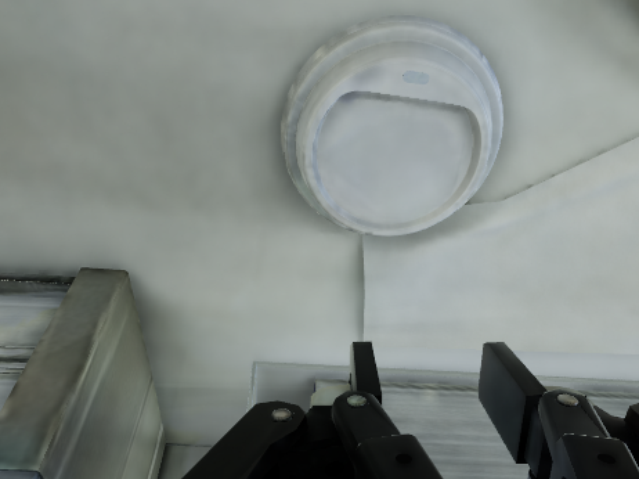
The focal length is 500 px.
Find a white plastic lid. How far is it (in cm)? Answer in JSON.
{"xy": [375, 93], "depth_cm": 18.7}
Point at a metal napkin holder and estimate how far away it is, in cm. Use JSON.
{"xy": [85, 438], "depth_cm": 21.7}
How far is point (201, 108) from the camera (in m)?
0.20
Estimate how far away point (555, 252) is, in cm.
25.2
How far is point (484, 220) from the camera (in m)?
0.24
